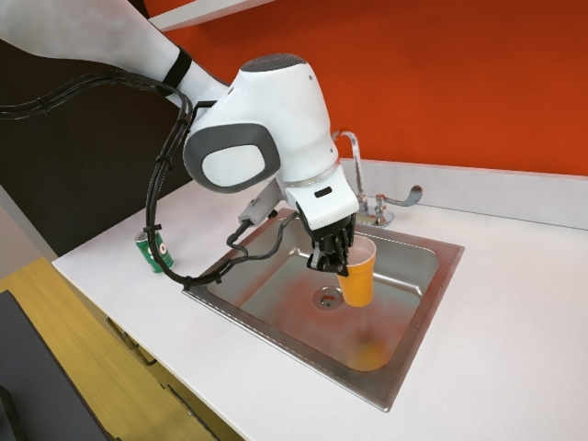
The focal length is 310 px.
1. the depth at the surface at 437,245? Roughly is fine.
63 centimetres
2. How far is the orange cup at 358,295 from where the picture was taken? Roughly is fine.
58 centimetres
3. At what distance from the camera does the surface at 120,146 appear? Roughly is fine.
103 centimetres
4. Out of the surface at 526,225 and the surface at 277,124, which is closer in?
the surface at 277,124
